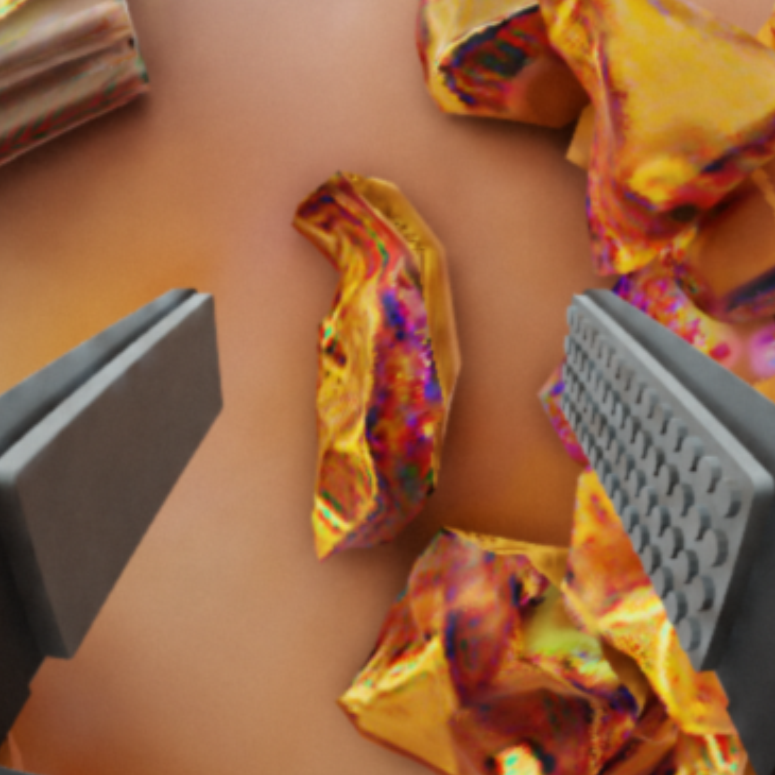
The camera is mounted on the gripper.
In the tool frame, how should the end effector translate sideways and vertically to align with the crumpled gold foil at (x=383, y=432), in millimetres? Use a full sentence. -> The in-plane displacement from the gripper axis to the crumpled gold foil at (x=383, y=432) amounts to 2 millimetres left and 36 millimetres down.
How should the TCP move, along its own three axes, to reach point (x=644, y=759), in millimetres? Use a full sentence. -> In the end effector's own frame, reaching point (x=644, y=759) takes a move of 82 millimetres right, 141 millimetres down and 22 millimetres forward.
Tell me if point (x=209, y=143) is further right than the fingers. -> No.
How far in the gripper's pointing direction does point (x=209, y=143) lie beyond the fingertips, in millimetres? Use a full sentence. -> The approach depth from the fingertips to point (x=209, y=143) is about 94 millimetres.
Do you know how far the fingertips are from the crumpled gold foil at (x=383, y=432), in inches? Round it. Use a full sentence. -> The distance separating the crumpled gold foil at (x=383, y=432) from the fingertips is 2 inches.
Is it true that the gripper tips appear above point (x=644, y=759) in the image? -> Yes.
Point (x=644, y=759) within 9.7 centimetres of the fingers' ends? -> No.
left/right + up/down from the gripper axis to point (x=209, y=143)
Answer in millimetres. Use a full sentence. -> The alignment correction needed for point (x=209, y=143) in the gripper's frame is 56 millimetres left and 34 millimetres up.
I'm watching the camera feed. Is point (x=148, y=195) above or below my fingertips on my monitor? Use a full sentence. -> Point (x=148, y=195) appears above the fingertips in the photo.
